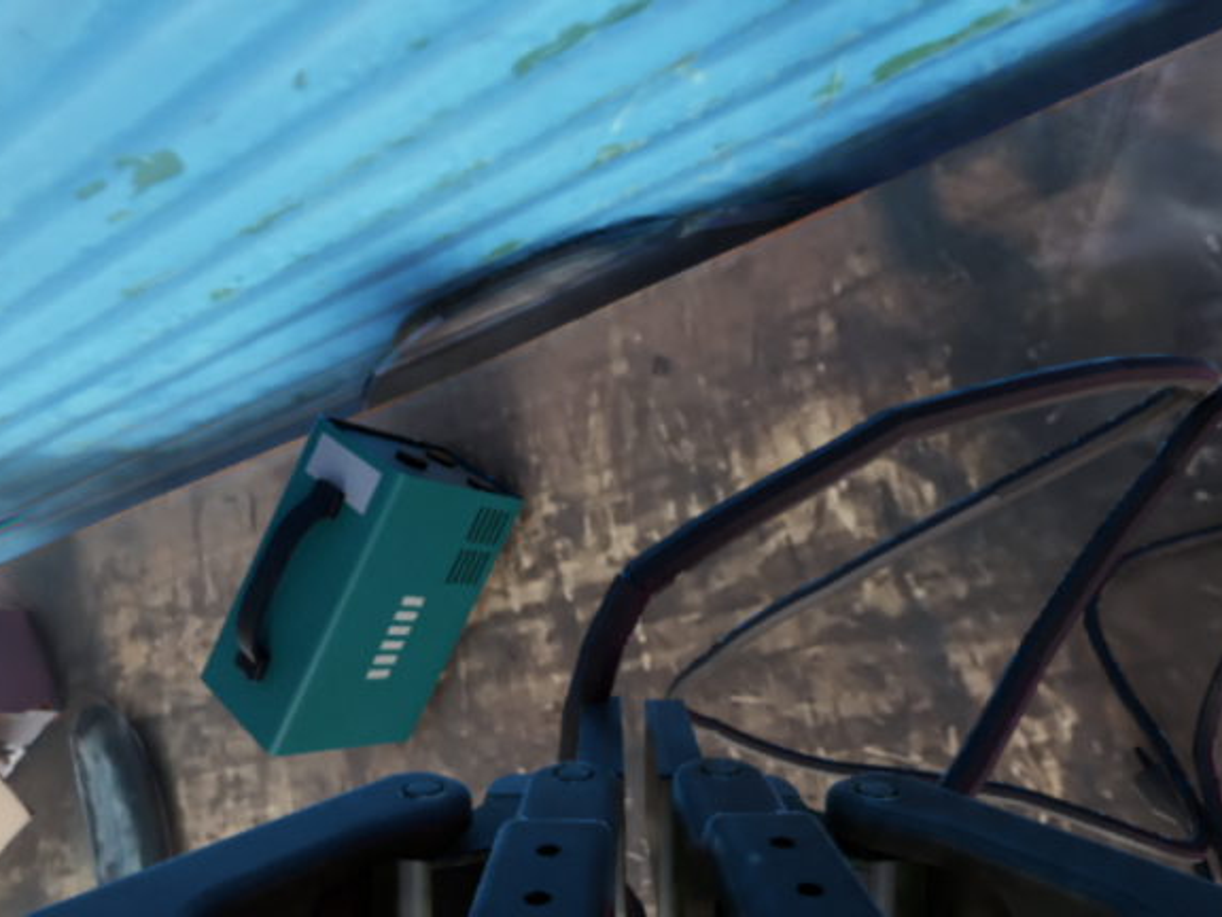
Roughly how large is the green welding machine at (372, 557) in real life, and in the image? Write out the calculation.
Physical span ~ 26.5 cm
Edge pixels: (278, 755), (428, 443)
Span in pixels = sqrt((428 - 278)**2 + (755 - 443)**2) = 346 px
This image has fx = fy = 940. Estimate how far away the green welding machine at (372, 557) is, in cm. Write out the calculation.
Distance = focal length * physical span / span in pixels = 940 * 26.5 / 346 = 72.0 cm
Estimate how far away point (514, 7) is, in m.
0.544
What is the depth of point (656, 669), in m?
0.680
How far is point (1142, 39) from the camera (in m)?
0.652
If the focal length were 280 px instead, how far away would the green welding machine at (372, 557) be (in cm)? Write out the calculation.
Distance = focal length * physical span / span in pixels = 280 * 26.5 / 346 = 21.4 cm
